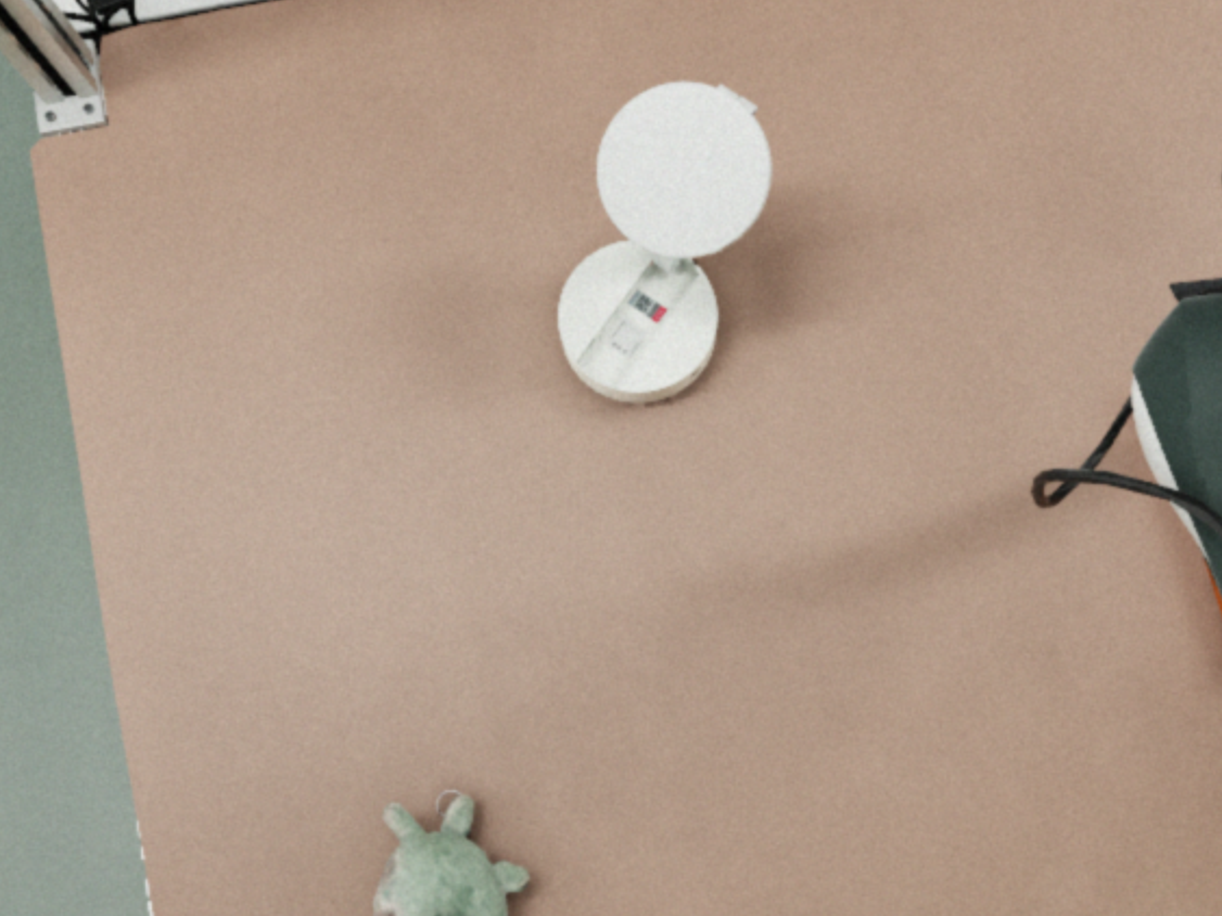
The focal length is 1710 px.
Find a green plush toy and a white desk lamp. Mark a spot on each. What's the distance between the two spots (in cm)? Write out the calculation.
Green plush toy: at (422, 893), depth ≈ 113.7 cm
White desk lamp: at (658, 187), depth ≈ 114.0 cm
Difference across the image ≈ 49.6 cm
Depth difference = 114.0 − 113.7 = 0.3 cm
Total distance = √(difference across the image² + depth difference²) = √(49.6² + 0.3²) = 49.6 cm
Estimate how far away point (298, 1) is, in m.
1.376
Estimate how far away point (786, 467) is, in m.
1.300
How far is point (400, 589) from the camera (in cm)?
125.0
